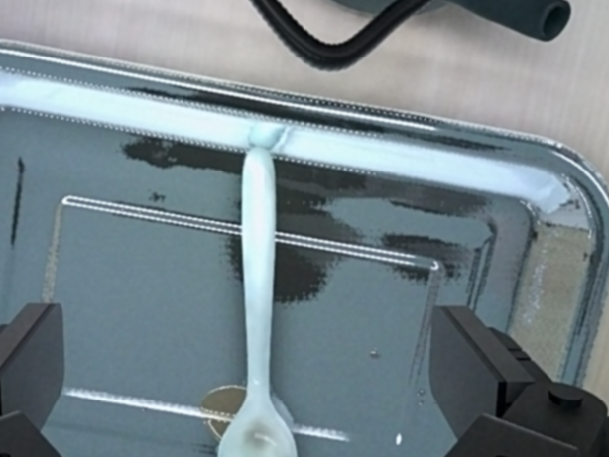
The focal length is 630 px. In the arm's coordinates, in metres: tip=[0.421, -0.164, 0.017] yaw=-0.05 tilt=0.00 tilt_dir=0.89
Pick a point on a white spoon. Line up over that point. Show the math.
White spoon: pixel (260, 442)
Where the gripper would land: (245, 239)
Error right in the picture: about 0.007 m
Error up in the picture: about -0.085 m
Picture right, in the arm's axes = (cos(yaw), sin(yaw)) = (cos(-0.05), sin(-0.05)) = (0.999, -0.050)
Picture up, in the arm's axes = (-sin(yaw), cos(yaw)) = (0.050, 0.999)
Move = error right * picture right + error up * picture up = 0.007 * (0.999, -0.050) + (-0.085) * (0.050, 0.999) = (0.003, -0.085) m
New position = tip + move = (0.421, -0.164) + (0.003, -0.085) = (0.424, -0.249) m
Distance to move = sqrt(0.003^2 + (-0.085)^2) = 0.085 m
Lined up to begin with (within 0.02 m)? 0.085 >= 0.02, so no
